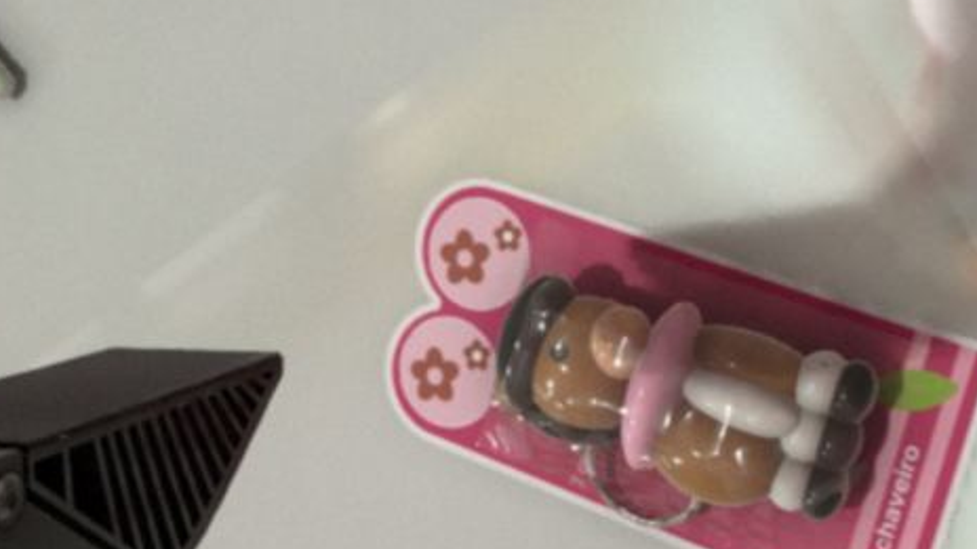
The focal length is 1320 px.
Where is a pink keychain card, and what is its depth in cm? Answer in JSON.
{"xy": [733, 369], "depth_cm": 25.1}
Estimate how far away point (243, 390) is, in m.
0.179
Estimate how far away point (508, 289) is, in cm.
29.2
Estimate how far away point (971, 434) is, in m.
0.256
